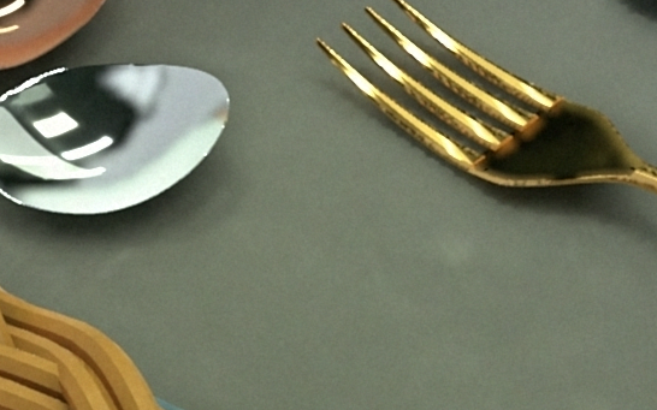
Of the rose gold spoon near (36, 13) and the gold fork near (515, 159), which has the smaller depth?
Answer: the gold fork
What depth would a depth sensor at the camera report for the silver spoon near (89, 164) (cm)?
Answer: roughly 21.3 cm
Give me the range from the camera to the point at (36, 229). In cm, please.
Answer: roughly 20.5 cm
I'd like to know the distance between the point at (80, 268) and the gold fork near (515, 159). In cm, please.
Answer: roughly 7.3 cm
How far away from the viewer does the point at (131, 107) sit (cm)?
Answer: roughly 21.6 cm
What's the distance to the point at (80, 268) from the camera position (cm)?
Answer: roughly 19.8 cm
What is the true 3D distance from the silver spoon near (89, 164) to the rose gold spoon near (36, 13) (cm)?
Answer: roughly 4.8 cm
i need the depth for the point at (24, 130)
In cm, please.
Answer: roughly 21.3 cm
